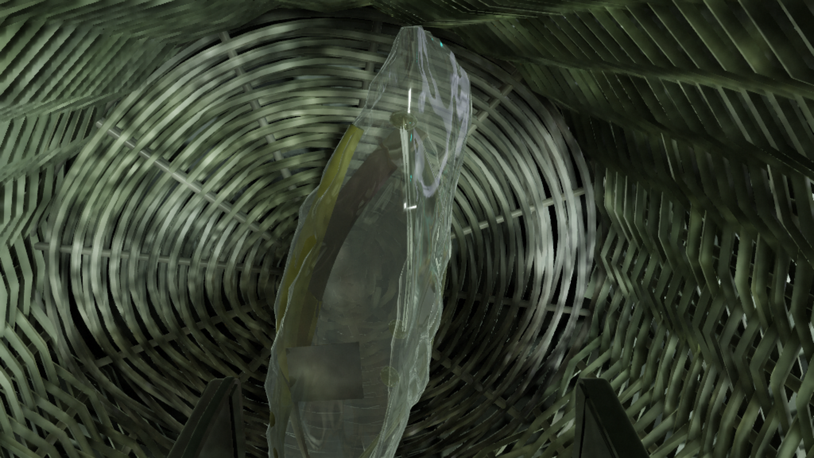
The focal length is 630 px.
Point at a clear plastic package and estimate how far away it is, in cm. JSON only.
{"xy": [333, 329], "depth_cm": 17.3}
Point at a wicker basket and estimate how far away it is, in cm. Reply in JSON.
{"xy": [645, 96], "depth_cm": 12.8}
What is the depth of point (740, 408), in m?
0.17
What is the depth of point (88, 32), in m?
0.11
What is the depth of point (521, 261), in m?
0.21
